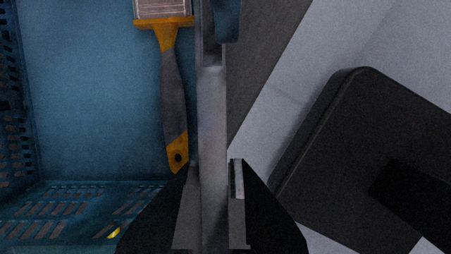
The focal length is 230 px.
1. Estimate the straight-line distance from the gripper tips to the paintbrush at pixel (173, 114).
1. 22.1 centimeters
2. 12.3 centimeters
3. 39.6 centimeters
2
